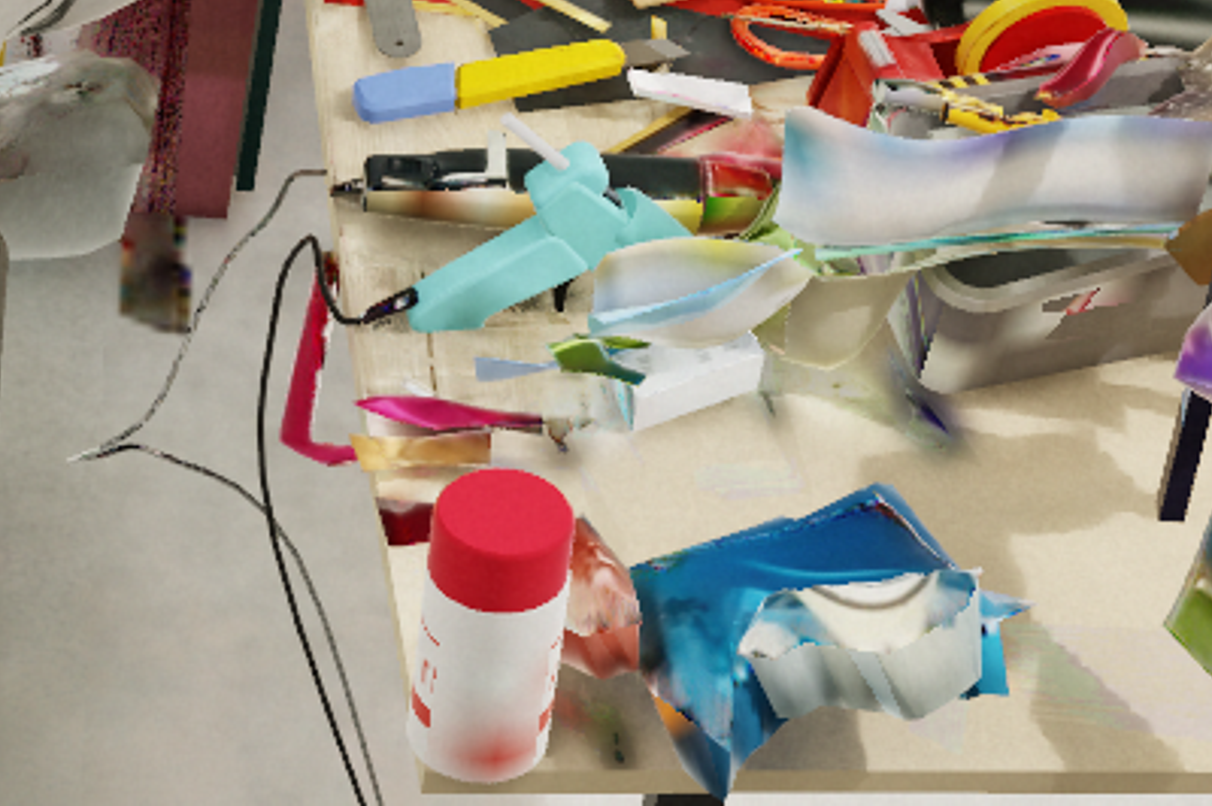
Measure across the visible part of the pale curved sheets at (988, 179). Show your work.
True size ≈ 23.4 cm
Endpoints: (782, 174), (1205, 186)
Size in pixels = √((1205 − 782)² + (186 − 174)²) = 423 px
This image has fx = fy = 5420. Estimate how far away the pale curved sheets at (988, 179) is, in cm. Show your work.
Distance from the camera = focal length × true size / size in pixels = 5420 × 23.4 / 423 = 299.8 cm
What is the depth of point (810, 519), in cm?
282.5
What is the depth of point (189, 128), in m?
4.025
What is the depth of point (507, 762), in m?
2.741
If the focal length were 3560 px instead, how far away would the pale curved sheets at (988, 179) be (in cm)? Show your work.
Distance from the camera = focal length × true size / size in pixels = 3560 × 23.4 / 423 = 196.9 cm
